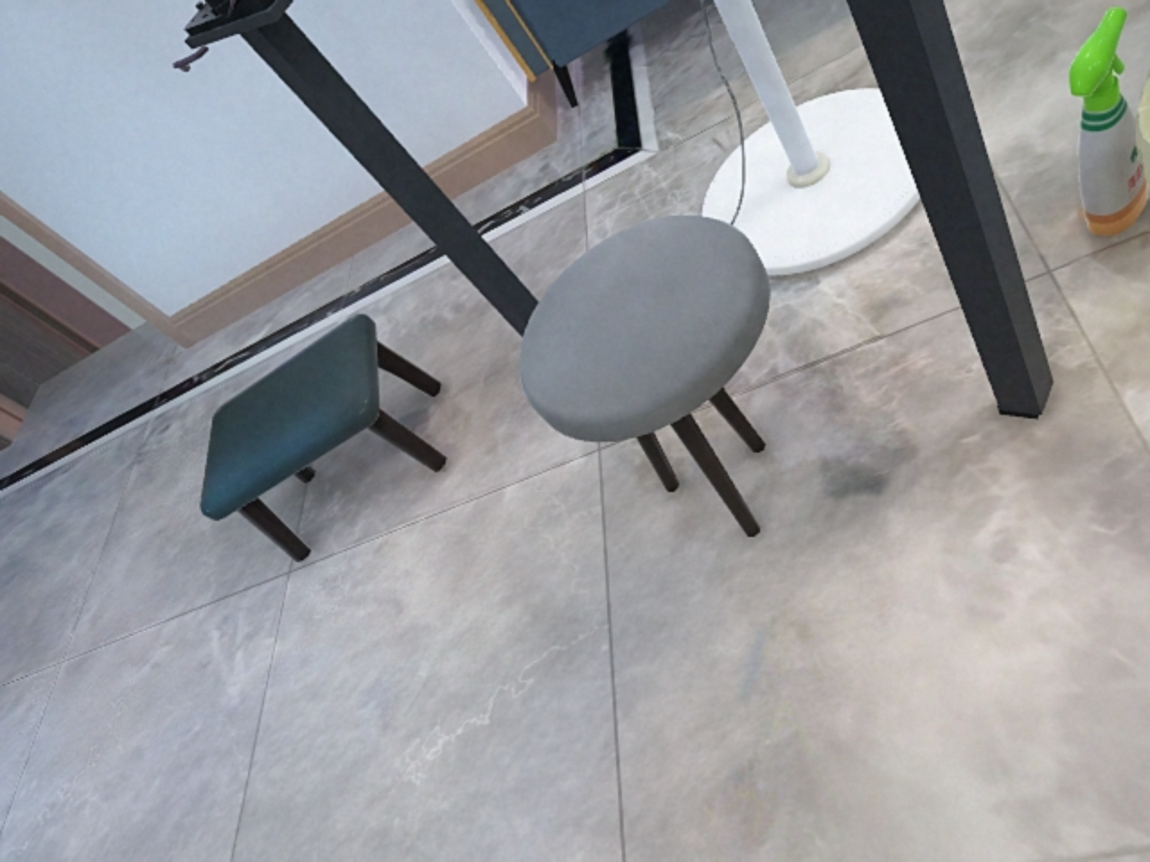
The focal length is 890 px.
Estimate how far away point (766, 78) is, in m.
1.144
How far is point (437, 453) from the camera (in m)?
1.404
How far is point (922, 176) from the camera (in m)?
0.714
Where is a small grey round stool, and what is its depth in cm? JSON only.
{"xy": [649, 304], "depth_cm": 89.6}
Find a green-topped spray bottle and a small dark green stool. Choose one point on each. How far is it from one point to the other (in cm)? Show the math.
Green-topped spray bottle: pixel (1102, 160), depth ≈ 93.0 cm
Small dark green stool: pixel (290, 437), depth ≈ 134.0 cm
Gap in the image plane ≈ 102.5 cm
Depth gap = 134.0 − 93.0 = 41.0 cm
Total distance = √(gap in the image plane² + depth gap²) = √(102.5² + 41.0²) = 110.4 cm
